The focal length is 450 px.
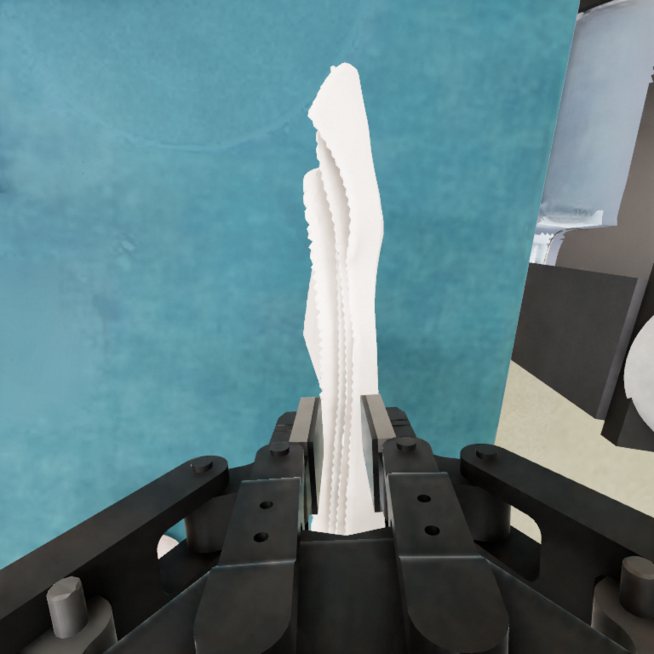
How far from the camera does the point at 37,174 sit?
0.395 meters

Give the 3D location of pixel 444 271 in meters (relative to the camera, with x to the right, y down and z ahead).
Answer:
(0.107, -0.051, 0.410)

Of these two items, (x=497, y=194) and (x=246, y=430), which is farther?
(x=246, y=430)

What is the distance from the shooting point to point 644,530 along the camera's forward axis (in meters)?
0.078

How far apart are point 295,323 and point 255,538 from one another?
34.8 centimetres

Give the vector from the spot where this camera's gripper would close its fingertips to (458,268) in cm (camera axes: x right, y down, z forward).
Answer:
(11.5, -8.8, 25.8)

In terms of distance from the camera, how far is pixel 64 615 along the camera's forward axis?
0.233ft

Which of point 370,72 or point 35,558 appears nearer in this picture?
point 35,558

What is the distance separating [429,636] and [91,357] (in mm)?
446

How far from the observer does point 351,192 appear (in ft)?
0.560

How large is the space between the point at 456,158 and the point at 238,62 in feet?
0.663

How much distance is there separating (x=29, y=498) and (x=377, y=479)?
0.485 m

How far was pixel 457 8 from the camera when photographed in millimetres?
366

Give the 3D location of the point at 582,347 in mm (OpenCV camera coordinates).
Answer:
(273, 21, 480)

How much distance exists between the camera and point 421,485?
8.6 centimetres

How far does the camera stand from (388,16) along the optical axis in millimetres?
368

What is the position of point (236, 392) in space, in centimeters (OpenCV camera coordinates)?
(-8.8, 6.4, 43.5)

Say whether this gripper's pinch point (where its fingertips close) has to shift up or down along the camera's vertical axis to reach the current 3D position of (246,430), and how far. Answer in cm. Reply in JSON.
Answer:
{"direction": "down", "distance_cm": 6.7}

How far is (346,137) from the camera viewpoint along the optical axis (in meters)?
0.169

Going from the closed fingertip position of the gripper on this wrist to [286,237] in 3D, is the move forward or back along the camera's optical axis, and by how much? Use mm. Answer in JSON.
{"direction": "forward", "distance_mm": 253}

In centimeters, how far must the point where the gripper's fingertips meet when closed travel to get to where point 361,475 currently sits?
5.7

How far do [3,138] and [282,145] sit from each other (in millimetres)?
242

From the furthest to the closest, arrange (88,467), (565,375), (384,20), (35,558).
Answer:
(565,375), (88,467), (384,20), (35,558)

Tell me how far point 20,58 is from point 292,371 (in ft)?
1.161

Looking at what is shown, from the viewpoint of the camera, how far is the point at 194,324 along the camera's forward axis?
422 mm

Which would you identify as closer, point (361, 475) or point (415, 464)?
point (415, 464)

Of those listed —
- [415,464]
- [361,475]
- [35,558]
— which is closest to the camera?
[35,558]
